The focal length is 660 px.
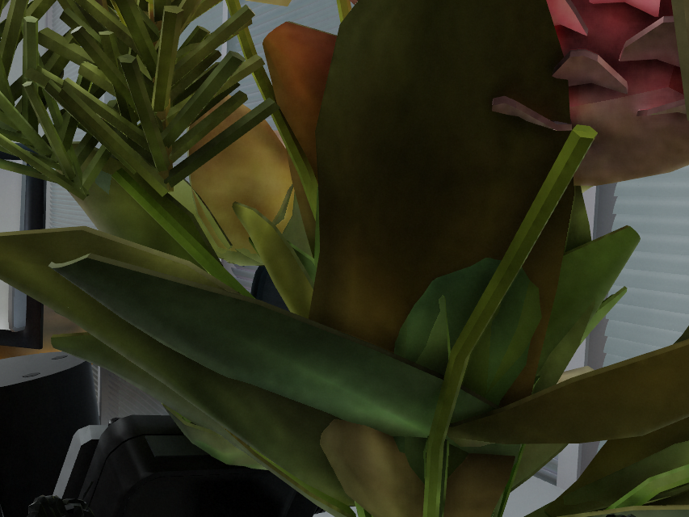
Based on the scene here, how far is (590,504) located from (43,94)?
114 mm

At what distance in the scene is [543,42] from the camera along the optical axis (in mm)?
69

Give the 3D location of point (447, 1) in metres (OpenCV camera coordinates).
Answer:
(0.010, -0.025, 0.063)

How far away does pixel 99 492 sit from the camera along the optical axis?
0.131 meters

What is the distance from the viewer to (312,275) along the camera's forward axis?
0.111 meters

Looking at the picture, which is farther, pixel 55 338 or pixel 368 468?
pixel 55 338

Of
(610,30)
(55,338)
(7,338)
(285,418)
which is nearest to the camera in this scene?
(610,30)

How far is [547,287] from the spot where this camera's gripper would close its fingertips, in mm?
47

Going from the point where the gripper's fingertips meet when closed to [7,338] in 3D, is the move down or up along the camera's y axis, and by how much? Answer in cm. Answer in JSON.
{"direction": "down", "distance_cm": 14.2}

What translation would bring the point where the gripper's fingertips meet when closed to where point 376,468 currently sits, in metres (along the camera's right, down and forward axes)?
(0.005, -0.011, 0.001)

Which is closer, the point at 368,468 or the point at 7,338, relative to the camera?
the point at 368,468

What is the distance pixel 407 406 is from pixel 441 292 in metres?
0.016

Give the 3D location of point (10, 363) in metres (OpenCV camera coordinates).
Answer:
(-0.116, 0.037, 0.231)

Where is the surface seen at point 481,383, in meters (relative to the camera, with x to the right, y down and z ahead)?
(0.020, 0.018, 0.096)

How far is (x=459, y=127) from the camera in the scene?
74mm

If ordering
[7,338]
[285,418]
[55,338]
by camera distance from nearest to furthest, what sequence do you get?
[285,418] → [55,338] → [7,338]

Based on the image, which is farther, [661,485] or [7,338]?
[7,338]

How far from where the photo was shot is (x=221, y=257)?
15.2 cm

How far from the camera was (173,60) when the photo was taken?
0.090 metres

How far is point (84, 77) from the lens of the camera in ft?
0.323

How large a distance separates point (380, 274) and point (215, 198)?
0.210ft

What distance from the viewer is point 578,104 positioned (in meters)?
0.077

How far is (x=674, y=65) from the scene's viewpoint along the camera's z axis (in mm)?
72

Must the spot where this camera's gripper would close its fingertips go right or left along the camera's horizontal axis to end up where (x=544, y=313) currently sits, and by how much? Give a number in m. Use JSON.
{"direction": "right", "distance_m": 0.029}

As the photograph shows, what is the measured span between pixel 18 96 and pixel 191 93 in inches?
1.07

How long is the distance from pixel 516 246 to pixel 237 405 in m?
0.047

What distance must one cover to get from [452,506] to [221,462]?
0.185ft
